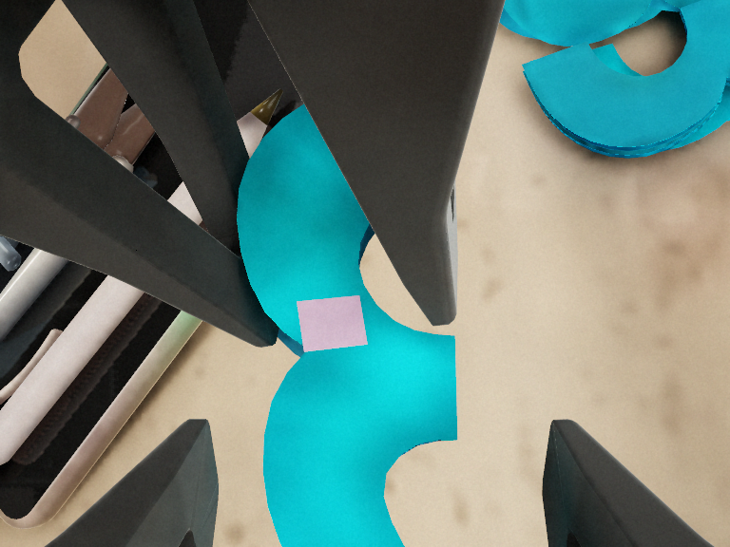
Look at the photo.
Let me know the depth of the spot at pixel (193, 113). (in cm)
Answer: Approx. 11.5 centimetres.
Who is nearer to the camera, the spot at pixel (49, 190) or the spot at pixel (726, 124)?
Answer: The spot at pixel (49, 190).
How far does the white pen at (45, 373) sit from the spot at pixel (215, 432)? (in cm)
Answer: Approx. 4.9 centimetres.
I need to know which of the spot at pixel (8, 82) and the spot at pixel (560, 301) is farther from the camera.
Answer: The spot at pixel (560, 301).
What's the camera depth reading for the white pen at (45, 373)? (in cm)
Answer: Approx. 22.1 centimetres.
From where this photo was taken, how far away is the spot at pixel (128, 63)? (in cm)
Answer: Approx. 11.3 centimetres.
